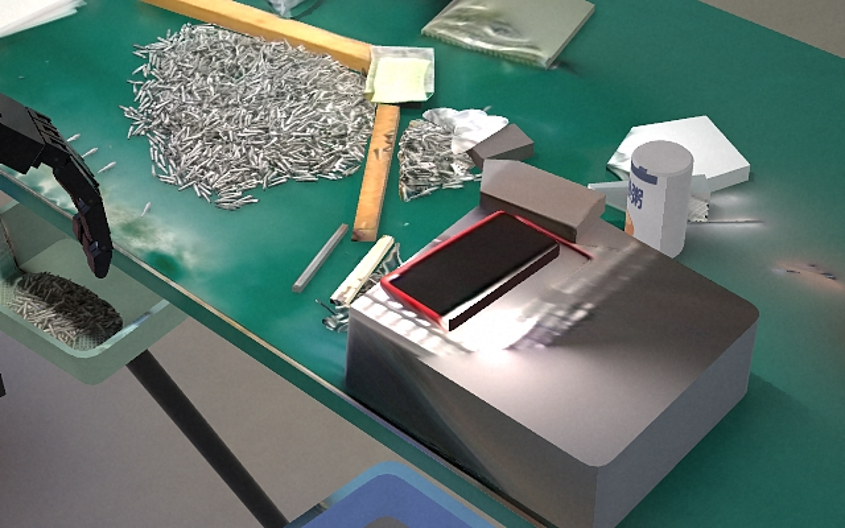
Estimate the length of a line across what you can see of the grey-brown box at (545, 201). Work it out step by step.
True size: about 12.8 cm
Edges: (481, 178), (596, 220)
Size in the image = sqrt((596 - 481)^2 + (220 - 178)^2) = 122 px
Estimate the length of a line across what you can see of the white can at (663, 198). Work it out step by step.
True size: about 6.4 cm
Edges: (628, 194), (689, 201)
Size in the image = sqrt((689 - 628)^2 + (201 - 194)^2) = 61 px
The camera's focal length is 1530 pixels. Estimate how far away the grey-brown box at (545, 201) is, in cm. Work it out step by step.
Distance from the camera = focal length * true size / size in the image = 1530 * 12.8 / 122 = 160.5 cm
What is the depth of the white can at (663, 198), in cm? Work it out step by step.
Distance from the camera = focal length * true size / size in the image = 1530 * 6.4 / 61 = 160.5 cm
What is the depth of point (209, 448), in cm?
213.5
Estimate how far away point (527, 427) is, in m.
1.347
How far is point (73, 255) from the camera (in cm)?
193.7
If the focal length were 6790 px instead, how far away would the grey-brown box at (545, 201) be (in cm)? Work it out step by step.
Distance from the camera = focal length * true size / size in the image = 6790 * 12.8 / 122 = 712.4 cm
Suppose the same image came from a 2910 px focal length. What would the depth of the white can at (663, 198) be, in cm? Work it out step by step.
Distance from the camera = focal length * true size / size in the image = 2910 * 6.4 / 61 = 305.3 cm
